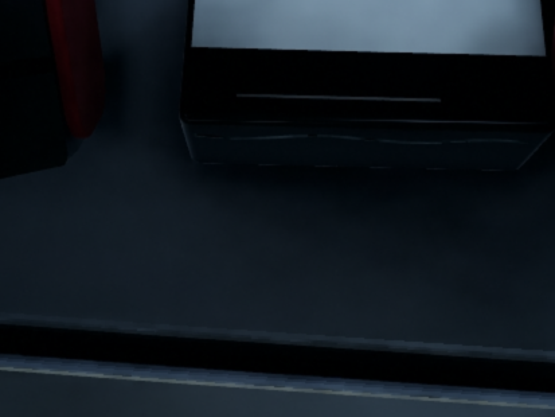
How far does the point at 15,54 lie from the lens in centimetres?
12.5

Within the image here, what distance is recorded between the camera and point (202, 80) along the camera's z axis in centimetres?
14.9

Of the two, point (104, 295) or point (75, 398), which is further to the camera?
point (75, 398)

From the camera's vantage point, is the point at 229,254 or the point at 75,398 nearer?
the point at 229,254

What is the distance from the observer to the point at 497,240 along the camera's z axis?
0.160 m

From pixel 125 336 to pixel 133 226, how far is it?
25 mm

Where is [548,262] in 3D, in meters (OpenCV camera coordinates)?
(0.062, 0.012, 0.158)

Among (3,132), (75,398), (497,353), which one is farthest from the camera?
(75,398)

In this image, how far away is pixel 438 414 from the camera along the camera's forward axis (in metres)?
0.591

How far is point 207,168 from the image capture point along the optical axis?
6.73 inches

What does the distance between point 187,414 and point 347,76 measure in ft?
1.665

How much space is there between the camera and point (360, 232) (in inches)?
6.42

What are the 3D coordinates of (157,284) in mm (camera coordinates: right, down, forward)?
(-27, 17, 161)

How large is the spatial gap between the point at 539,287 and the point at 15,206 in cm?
12.2

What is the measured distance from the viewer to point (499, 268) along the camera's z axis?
0.158 metres

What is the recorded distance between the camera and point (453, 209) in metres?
0.164

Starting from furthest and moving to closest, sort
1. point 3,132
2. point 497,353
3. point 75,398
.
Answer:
point 75,398, point 497,353, point 3,132

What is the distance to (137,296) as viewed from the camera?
0.160 metres

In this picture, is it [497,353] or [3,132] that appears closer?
[3,132]

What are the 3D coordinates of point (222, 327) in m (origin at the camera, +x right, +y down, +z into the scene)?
(-0.012, 0.026, 0.157)

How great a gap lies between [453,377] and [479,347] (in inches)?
0.44

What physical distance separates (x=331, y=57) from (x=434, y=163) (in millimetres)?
35

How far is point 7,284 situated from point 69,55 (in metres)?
0.059
